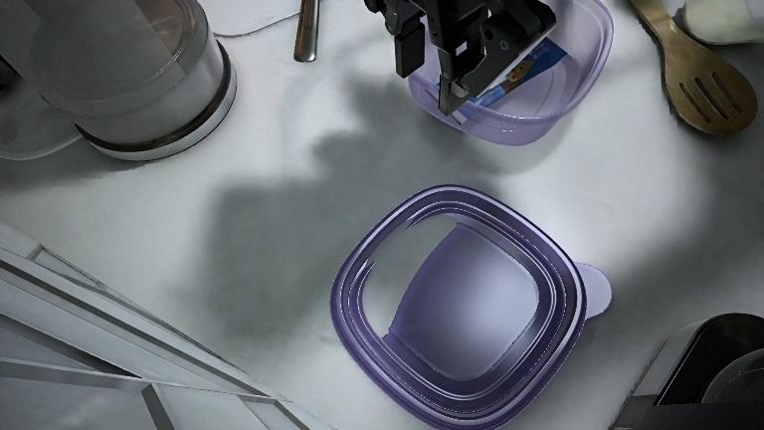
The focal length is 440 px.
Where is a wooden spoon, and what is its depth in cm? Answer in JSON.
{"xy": [686, 56], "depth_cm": 40.9}
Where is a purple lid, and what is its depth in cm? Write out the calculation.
Position in the image: (513, 315)
Edges: (366, 234), (551, 378)
Size in pixels = √((551 − 366)² + (378 − 234)²) = 234 px
Actual size ≈ 16.9 cm
Depth = focal length × actual size ÷ size in pixels = 440 × 16.9 ÷ 234 = 31.8 cm
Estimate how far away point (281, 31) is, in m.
0.470
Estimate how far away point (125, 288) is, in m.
0.359
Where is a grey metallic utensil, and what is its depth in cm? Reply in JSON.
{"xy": [310, 9], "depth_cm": 46.6}
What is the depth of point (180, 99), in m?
0.373
